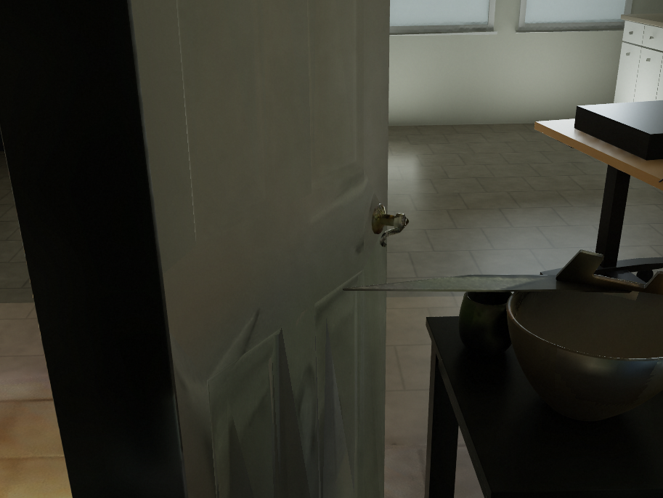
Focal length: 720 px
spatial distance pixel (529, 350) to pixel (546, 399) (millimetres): 110
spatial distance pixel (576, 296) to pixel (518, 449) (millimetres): 302
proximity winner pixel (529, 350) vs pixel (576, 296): pixel (529, 350)
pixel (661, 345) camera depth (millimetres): 1119
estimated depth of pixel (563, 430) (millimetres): 1081
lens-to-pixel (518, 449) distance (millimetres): 1040
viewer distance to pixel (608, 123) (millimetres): 2620
